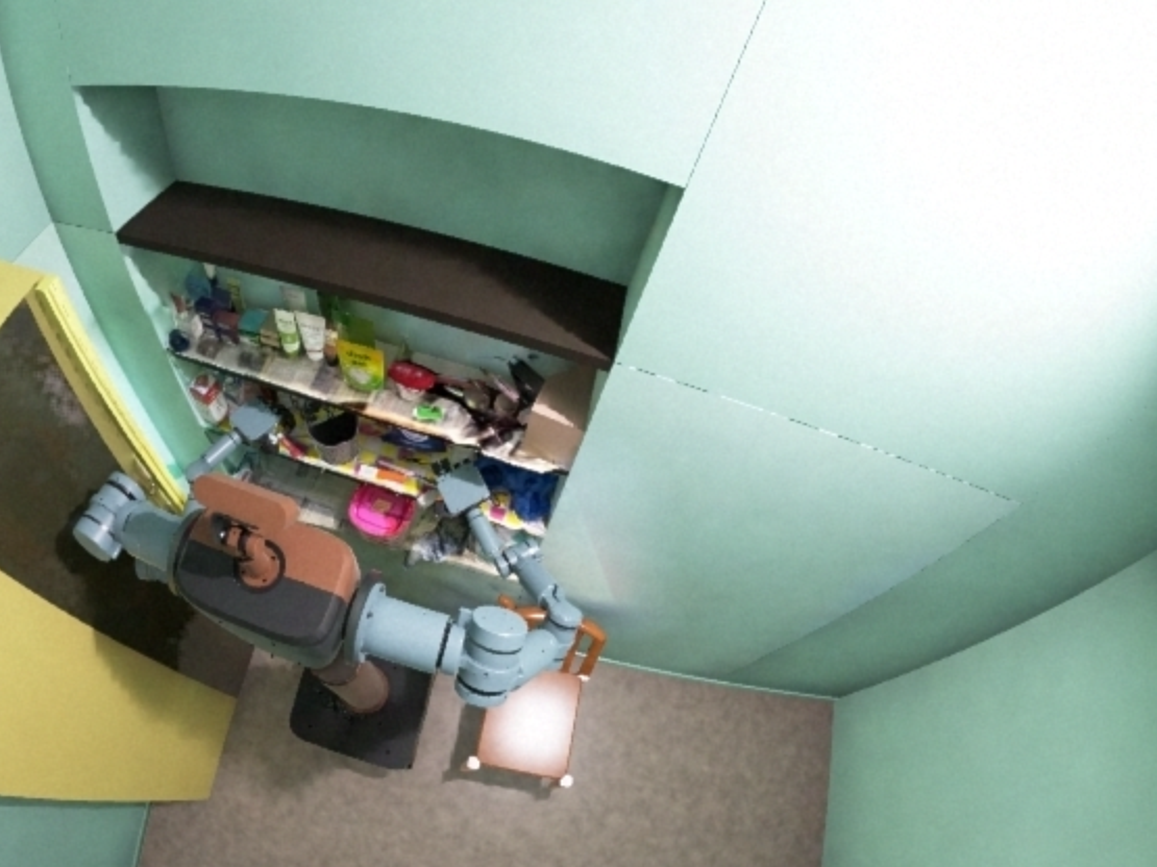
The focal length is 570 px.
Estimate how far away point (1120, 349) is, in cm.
68.2
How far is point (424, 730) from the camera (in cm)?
204.0
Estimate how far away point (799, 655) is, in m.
2.010
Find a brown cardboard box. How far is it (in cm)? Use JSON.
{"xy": [555, 430], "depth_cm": 113.4}
